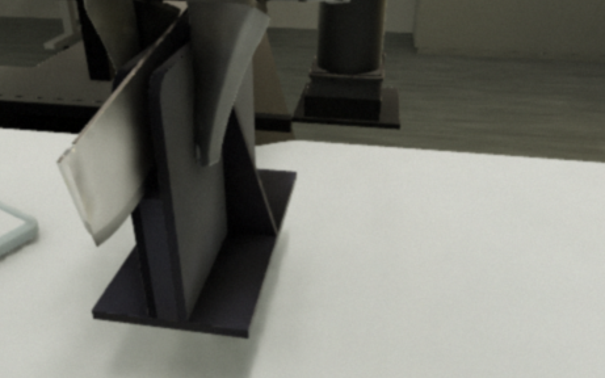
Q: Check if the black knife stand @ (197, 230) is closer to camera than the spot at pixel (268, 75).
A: Yes
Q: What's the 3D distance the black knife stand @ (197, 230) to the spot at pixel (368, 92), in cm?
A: 38.1
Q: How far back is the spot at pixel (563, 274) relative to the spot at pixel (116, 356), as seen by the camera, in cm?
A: 8.0
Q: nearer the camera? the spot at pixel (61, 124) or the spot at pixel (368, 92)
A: spot at pixel (368, 92)
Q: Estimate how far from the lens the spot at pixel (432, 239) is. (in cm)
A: 42.1
